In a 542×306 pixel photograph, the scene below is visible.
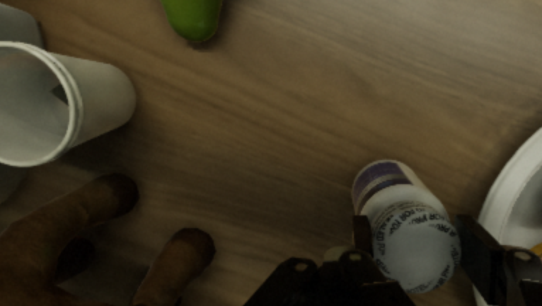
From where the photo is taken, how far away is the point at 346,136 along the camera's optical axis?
0.728ft

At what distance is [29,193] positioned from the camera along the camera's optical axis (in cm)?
27.7

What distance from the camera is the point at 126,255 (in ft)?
0.896

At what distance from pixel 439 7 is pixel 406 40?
0.090ft

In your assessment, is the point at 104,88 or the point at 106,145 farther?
the point at 106,145

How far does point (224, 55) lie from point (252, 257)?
0.464ft

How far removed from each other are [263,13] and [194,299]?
21.0cm

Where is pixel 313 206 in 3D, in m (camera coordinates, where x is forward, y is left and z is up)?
(0.237, -0.032, -0.036)

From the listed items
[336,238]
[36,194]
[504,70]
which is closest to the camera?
[504,70]

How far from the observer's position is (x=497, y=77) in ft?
0.636

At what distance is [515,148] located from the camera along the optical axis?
0.659 feet

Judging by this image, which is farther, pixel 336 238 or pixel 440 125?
pixel 336 238

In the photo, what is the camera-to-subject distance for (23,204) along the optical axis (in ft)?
0.917

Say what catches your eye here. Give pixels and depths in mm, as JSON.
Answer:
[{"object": "white pill bottle", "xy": [382, 176], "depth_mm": 185}]

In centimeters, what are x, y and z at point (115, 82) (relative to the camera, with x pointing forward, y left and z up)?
(22.2, 9.1, 4.4)

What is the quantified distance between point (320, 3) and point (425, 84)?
84 mm

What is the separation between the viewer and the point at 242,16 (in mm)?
218

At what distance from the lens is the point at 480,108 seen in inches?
7.88
